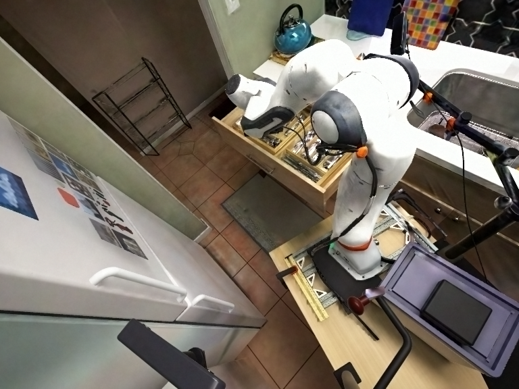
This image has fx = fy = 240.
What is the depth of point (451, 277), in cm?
68.8
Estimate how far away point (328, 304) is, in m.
0.91
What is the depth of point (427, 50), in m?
1.20
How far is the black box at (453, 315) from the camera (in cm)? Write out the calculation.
Physical span ≈ 11.4 cm
Endpoints: (444, 331), (468, 293)
Span in pixels = sqrt((468 - 444)^2 + (331 - 293)^2) = 45 px
Depth = focal length * physical span / span in pixels = 240 * 11.4 / 45 = 60.8 cm
